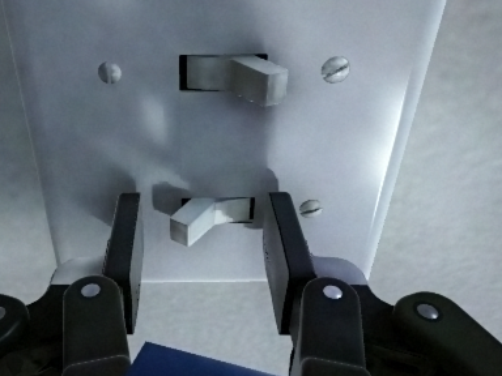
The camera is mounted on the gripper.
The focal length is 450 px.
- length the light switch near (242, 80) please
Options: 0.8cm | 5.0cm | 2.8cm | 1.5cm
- 2.8cm
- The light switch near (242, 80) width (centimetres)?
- 1.0cm
